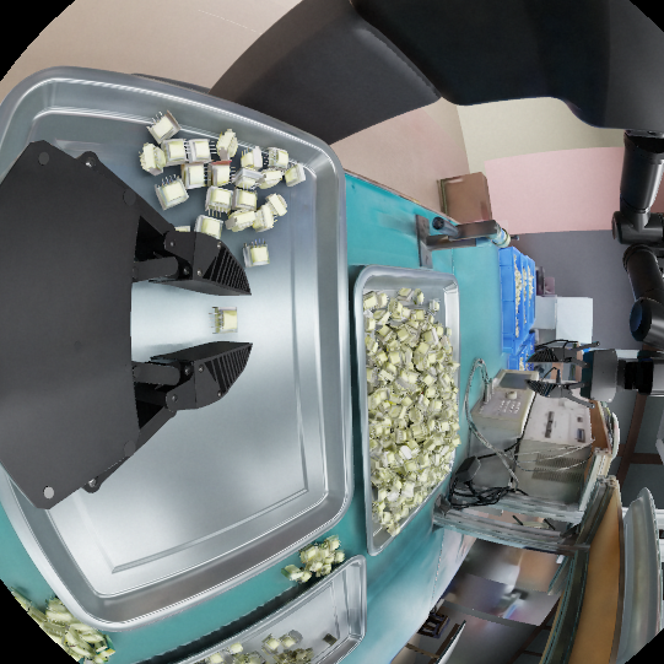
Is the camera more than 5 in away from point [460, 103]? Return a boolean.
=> true
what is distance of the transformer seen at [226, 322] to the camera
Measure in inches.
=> 7.3 in
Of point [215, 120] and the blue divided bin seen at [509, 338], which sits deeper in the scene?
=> the blue divided bin seen at [509, 338]
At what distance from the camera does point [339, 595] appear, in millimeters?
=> 300 mm
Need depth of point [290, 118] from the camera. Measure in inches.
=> 11.9 in
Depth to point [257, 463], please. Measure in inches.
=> 8.6 in
